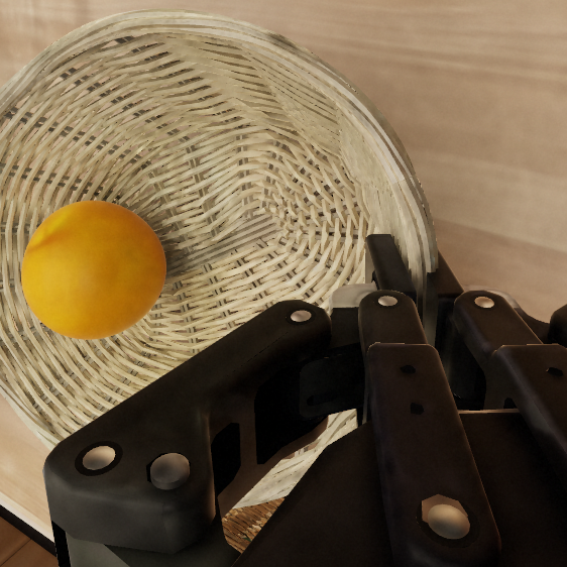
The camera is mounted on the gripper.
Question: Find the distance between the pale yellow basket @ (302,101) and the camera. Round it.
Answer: 16 cm.

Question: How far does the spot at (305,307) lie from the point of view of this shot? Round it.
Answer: 12 cm.

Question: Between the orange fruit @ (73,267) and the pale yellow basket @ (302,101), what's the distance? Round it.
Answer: Estimated: 11 cm.

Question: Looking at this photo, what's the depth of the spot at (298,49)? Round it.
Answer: 13 cm, roughly.

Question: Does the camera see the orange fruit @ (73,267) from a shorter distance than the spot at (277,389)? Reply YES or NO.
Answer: NO

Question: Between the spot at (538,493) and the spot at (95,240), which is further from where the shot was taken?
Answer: The spot at (95,240) is the more distant one.

